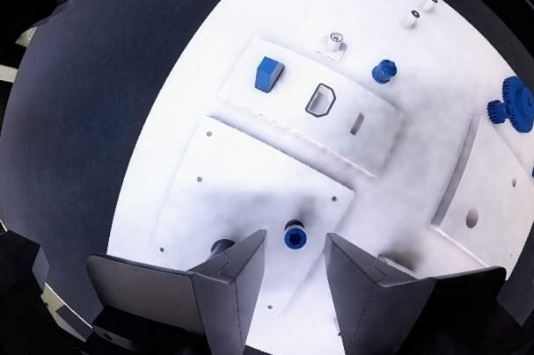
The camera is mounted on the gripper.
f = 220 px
To point right at the blue stepped cylinder at <386, 65>, I need to shift 62mm right and 101mm up.
You point straight at the spot at <461, 137> after moving 140mm right and 58mm up.
Measured from the fingertips, the small blue bolt is 14mm away.
